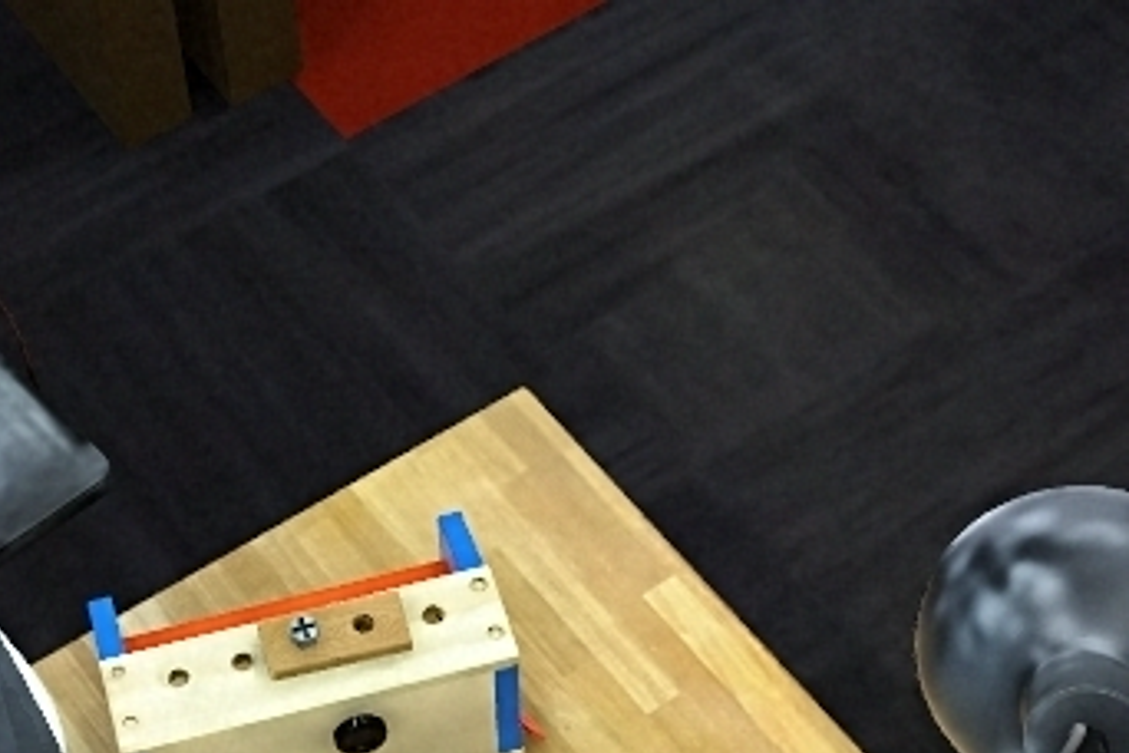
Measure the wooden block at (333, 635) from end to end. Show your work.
Real span ~ 8.8 cm
Edge pixels: (264, 651), (405, 619)
Span in the image = sqrt((405 - 264)**2 + (651 - 619)**2) = 145 px
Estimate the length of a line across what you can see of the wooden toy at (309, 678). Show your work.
Real span ~ 24.8 cm
Edge pixels: (116, 727), (511, 628)
Span in the image = sqrt((511 - 116)**2 + (727 - 628)**2) = 407 px
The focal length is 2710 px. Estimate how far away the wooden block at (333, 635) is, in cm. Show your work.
Distance = focal length * real span / span in the image = 2710 * 8.8 / 145 = 164.5 cm
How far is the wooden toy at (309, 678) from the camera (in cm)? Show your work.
Distance = focal length * real span / span in the image = 2710 * 24.8 / 407 = 165.1 cm
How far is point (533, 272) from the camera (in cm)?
297.8
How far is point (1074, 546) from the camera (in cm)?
123.5
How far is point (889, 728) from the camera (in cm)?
260.1
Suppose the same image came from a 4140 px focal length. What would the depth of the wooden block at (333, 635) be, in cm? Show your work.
Distance = focal length * real span / span in the image = 4140 * 8.8 / 145 = 251.3 cm
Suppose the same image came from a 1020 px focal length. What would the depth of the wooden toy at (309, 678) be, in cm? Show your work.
Distance = focal length * real span / span in the image = 1020 * 24.8 / 407 = 62.2 cm
